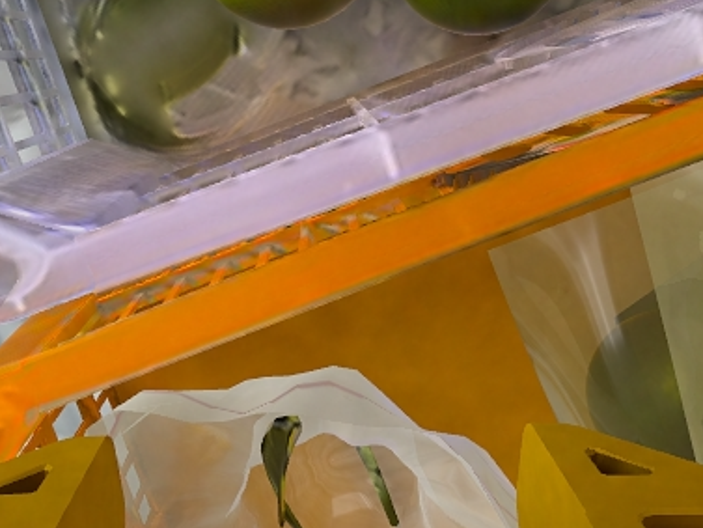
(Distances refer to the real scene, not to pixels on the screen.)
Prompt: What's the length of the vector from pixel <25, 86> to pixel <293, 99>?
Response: 3.6 inches

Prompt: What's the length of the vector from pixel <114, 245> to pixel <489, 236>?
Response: 3.2 inches

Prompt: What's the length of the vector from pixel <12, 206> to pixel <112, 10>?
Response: 4.8 inches

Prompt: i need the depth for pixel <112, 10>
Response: 11.3 inches

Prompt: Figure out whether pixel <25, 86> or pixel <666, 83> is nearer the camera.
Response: pixel <666, 83>

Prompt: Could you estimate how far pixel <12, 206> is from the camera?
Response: 7.5 inches

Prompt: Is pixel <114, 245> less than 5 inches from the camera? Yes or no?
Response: no

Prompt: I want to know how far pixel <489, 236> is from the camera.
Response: 7.5 inches

